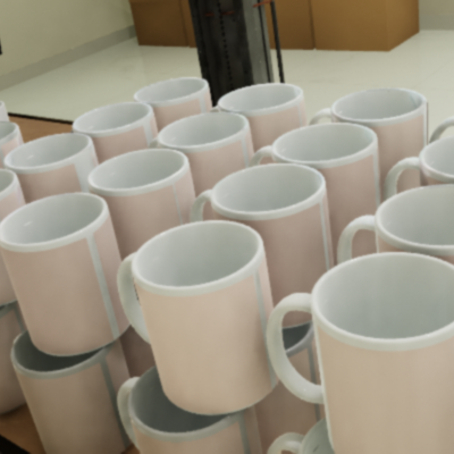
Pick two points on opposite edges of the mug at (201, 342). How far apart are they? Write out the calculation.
Actual size ≈ 12.5 cm
Edges: (184, 225), (213, 415)
Apparent size = √((213 − 184)² + (415 − 225)²) = 192 px
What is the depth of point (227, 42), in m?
1.562
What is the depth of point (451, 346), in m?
0.340
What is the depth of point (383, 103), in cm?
66.4
